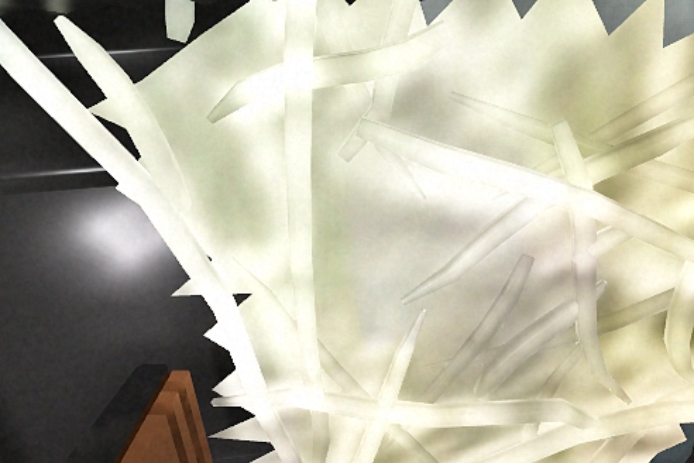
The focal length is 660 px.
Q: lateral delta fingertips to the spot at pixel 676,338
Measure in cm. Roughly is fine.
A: 3 cm right
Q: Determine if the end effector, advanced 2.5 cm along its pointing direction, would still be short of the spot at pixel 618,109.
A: no
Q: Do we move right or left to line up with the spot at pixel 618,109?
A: right
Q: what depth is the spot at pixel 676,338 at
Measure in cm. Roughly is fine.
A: 9 cm
